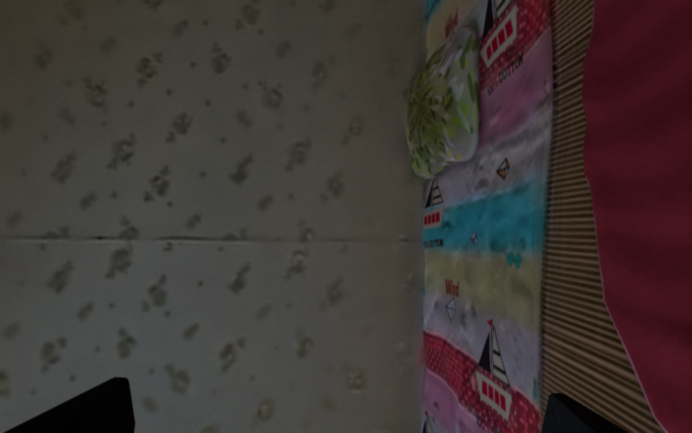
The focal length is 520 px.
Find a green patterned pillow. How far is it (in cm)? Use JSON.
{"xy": [445, 140], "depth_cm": 110.2}
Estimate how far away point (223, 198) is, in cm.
138.1
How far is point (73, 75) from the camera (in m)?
1.38
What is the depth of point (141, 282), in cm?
136.4
